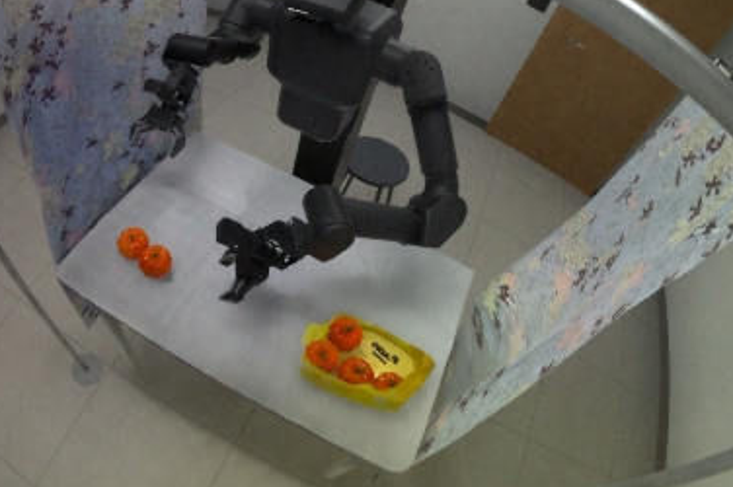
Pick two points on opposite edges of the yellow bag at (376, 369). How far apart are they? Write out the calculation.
True size ~ 29.6 cm
Edges: (302, 337), (420, 388)
Size in pixels = sqrt((420 - 302)**2 + (388 - 337)**2) = 129 px
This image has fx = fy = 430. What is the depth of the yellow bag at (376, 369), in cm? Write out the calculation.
Distance = focal length * true size / size in pixels = 430 * 29.6 / 129 = 98.7 cm
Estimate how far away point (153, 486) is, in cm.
140.0
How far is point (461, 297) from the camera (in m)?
1.217
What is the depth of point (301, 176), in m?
1.427
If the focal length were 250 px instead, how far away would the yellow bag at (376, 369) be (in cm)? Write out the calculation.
Distance = focal length * true size / size in pixels = 250 * 29.6 / 129 = 57.4 cm
